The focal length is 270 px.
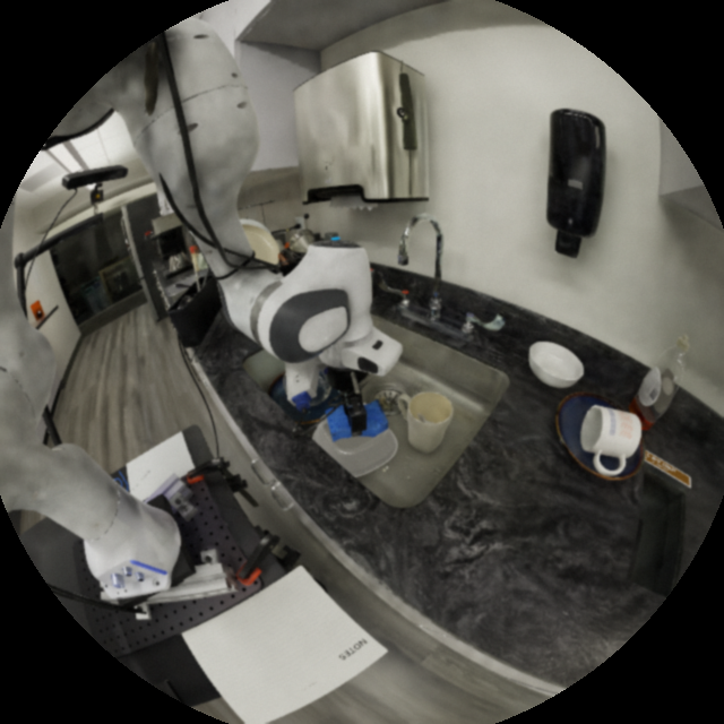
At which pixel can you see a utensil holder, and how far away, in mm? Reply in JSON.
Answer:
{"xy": [203, 310], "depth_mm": 627}

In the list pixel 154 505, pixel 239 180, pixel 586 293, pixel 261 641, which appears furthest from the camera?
pixel 586 293

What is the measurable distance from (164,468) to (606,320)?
42.18 inches

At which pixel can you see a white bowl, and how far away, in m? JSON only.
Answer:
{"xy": [546, 361], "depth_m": 0.527}

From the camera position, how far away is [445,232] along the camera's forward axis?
614 mm

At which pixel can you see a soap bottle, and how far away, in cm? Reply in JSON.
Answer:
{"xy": [646, 398], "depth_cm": 32.3}

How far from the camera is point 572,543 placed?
0.23 meters

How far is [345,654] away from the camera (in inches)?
8.50

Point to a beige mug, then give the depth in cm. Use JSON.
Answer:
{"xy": [423, 404], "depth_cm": 56.8}

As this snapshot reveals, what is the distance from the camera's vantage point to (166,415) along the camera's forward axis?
160.5 centimetres

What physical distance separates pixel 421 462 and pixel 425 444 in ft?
0.15

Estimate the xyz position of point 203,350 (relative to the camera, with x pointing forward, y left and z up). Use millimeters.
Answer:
(663, 452, 34)

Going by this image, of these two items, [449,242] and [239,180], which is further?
[449,242]

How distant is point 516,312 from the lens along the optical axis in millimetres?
566

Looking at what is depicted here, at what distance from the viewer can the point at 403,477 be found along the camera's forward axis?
1.655ft

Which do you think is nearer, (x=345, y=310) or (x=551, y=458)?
(x=345, y=310)

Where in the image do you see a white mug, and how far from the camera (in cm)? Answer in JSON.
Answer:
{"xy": [608, 440], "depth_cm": 28.0}

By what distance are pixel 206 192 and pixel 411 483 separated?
0.56 metres

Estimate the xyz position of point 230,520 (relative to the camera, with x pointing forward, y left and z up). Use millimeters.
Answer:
(404, 253, -306)

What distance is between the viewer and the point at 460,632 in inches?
6.76

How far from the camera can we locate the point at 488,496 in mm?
316

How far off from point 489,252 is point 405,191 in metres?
0.25
